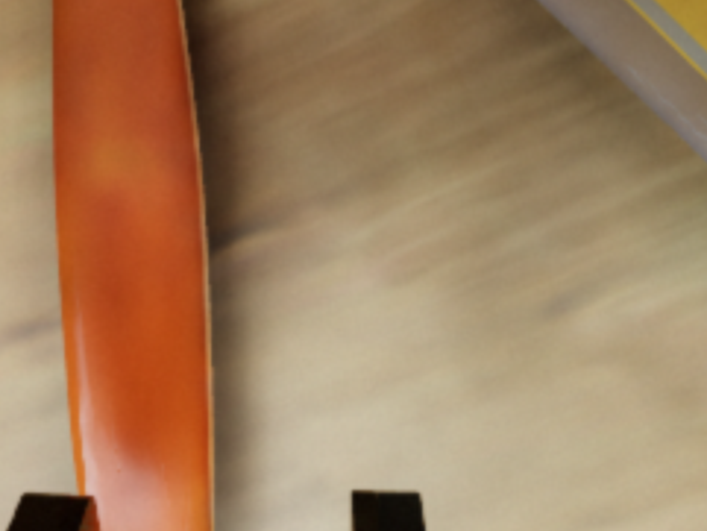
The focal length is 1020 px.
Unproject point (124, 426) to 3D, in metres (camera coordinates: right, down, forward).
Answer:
(-0.028, 0.019, 0.121)

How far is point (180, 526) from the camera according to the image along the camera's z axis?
0.13 m

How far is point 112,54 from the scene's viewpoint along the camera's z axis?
0.11m

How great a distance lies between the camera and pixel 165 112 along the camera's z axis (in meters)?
0.11

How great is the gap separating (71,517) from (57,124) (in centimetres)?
4.3

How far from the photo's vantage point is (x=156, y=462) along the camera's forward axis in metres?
0.12

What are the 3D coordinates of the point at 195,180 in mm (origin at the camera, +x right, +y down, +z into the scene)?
(-18, -10, 116)

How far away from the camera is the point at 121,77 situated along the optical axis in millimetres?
113

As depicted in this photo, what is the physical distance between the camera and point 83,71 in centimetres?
11.3

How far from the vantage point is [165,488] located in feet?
0.41

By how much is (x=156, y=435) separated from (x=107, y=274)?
0.068 ft

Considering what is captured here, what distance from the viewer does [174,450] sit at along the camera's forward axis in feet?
0.40
